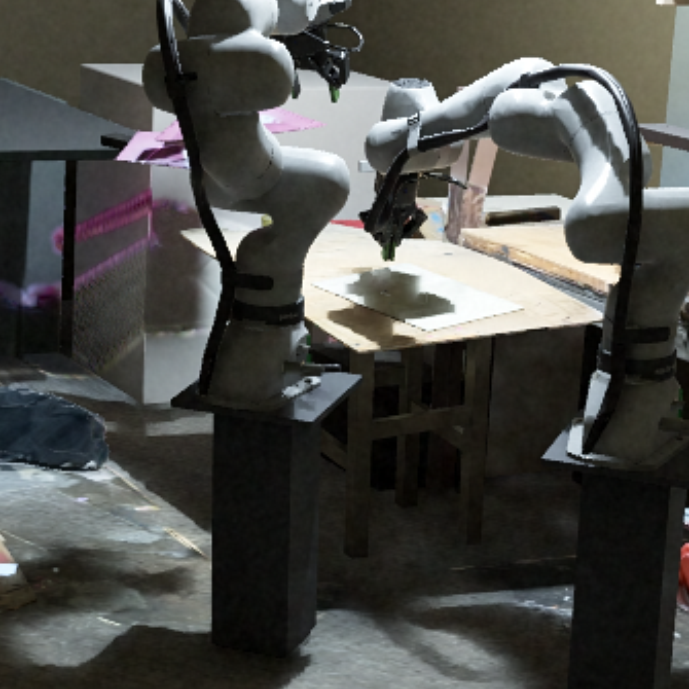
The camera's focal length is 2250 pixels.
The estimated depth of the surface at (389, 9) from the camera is 5.67 m.
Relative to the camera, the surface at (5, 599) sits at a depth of 3.88 m.
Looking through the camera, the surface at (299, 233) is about 3.53 m away.
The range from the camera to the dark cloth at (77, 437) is 4.69 m.
